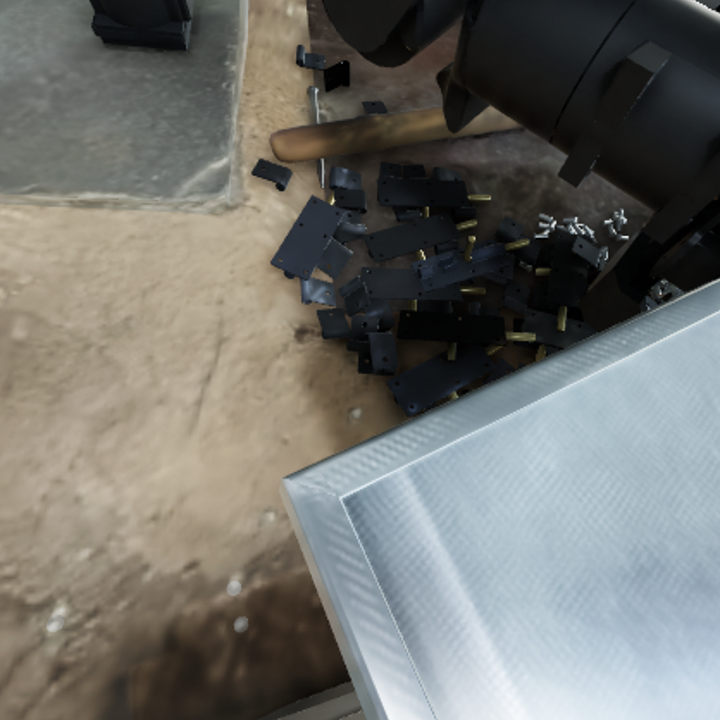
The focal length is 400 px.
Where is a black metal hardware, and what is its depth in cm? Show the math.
Location: (479, 329)
Opposite edges: (396, 334), (506, 341)
Span in pixels = sqrt((506 - 396)^2 + (341 - 334)^2) = 110 px
Real span ≈ 7.5 cm
Depth = focal length * real span / span in pixels = 400 * 7.5 / 110 = 27.3 cm
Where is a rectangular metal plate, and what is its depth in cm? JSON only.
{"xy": [438, 378], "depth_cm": 27.4}
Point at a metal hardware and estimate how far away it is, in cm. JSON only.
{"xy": [445, 269], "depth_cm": 30.1}
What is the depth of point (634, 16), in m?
0.131
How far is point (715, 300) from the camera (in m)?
0.095
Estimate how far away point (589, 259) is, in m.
0.319
